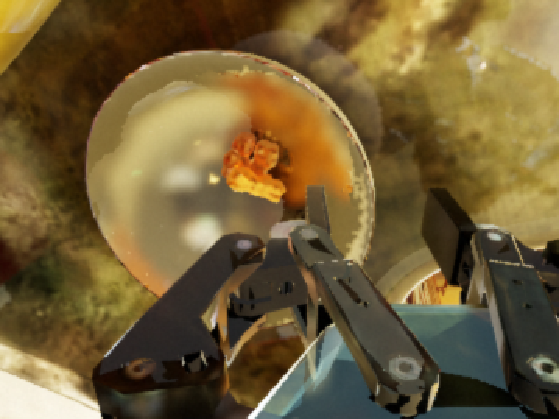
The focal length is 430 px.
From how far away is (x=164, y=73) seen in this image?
0.575 feet

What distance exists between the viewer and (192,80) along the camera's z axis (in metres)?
0.19

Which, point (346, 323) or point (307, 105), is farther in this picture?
point (307, 105)

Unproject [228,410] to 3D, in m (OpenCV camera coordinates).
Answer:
(-0.010, 0.038, 0.082)

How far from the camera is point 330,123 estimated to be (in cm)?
18.6

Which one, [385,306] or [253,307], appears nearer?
[385,306]

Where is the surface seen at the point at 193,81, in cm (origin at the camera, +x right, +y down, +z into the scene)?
(-3.7, -5.6, 18.9)

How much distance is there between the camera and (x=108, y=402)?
0.08 metres

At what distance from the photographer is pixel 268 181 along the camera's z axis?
214 mm

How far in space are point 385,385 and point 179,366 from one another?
37mm

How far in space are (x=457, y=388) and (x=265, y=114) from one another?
159 mm

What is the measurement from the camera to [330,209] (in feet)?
0.69

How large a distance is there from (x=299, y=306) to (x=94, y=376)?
65mm

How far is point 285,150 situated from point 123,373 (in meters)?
0.15

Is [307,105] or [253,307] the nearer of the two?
[253,307]

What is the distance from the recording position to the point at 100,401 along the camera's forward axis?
0.262 ft

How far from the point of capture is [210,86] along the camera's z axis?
0.20 metres
